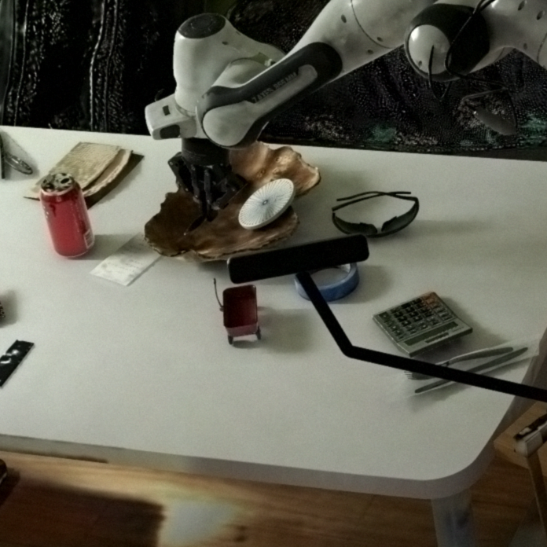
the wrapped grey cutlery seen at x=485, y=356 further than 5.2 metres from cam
no

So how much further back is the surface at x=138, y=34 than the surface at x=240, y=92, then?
That's about 0.87 metres.

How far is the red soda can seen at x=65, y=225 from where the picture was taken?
The depth is 4.37 metres.

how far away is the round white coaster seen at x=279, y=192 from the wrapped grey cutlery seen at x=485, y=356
Approximately 0.53 metres.

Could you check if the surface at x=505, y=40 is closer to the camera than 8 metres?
yes

